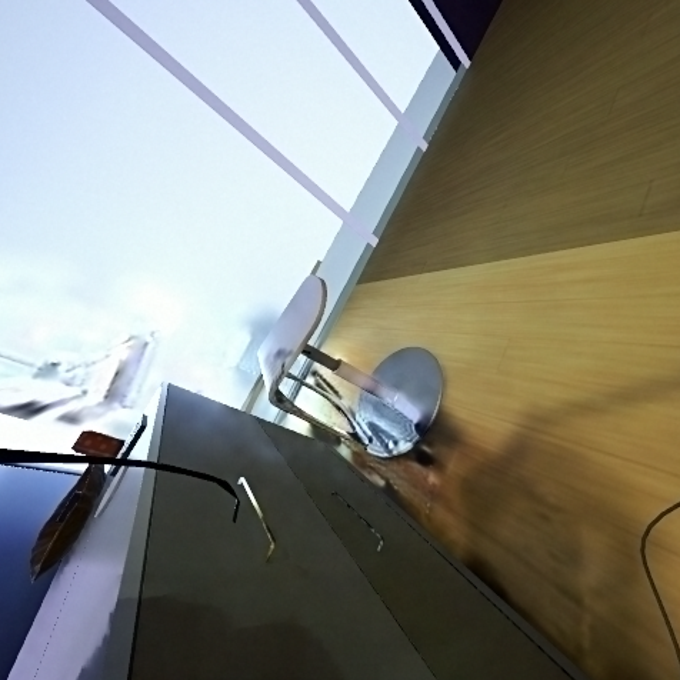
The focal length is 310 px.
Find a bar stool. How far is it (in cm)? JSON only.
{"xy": [395, 430], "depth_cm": 122.2}
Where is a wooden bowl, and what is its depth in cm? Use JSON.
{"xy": [46, 557], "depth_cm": 69.1}
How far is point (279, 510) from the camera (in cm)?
61.4
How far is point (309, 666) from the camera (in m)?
0.320
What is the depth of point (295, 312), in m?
1.068
